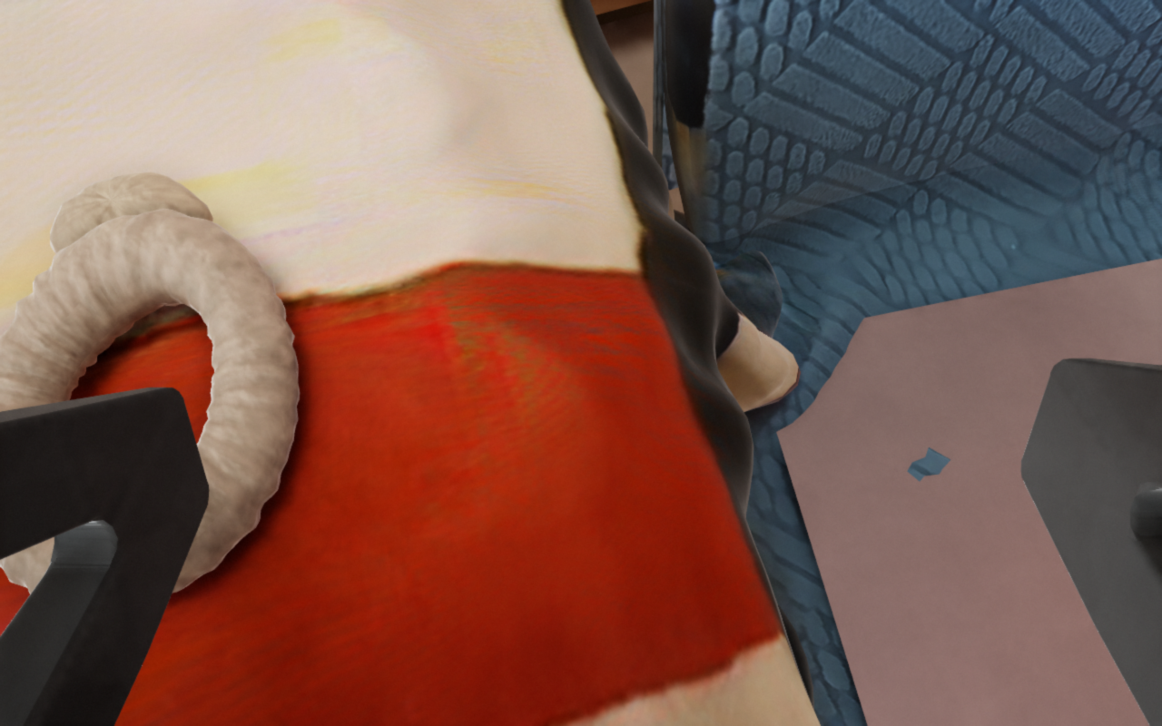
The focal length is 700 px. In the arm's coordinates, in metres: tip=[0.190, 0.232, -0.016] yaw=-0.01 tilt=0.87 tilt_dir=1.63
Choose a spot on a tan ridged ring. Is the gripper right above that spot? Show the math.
Tan ridged ring: at (153, 259)
Where the gripper would land: (625, 538)
Gap right in the picture ~ -0.083 m
Gap up in the picture ~ 0.044 m
Picture right, in the arm's axes = (cos(yaw), sin(yaw)) = (cos(-0.01), sin(-0.01)) = (1.000, -0.010)
Picture up, in the arm's axes = (-sin(yaw), cos(yaw)) = (0.010, 1.000)
Move = gap right * picture right + gap up * picture up = -0.083 * (1.000, -0.010) + 0.044 * (0.010, 1.000) = (-0.083, 0.045) m
Target = tip + move = (0.190, 0.232) + (-0.083, 0.045) = (0.107, 0.277) m
Distance to move = sqrt((-0.083)**2 + 0.045**2) = 0.094 m
Lined up (within 0.02 m)? 0.094 >= 0.02, so no
